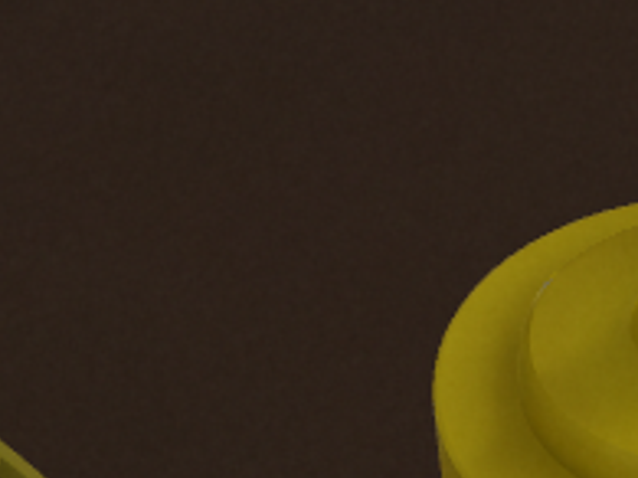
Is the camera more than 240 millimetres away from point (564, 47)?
yes
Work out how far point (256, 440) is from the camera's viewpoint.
440 millimetres
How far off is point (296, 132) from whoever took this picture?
529 millimetres
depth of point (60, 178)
529 millimetres
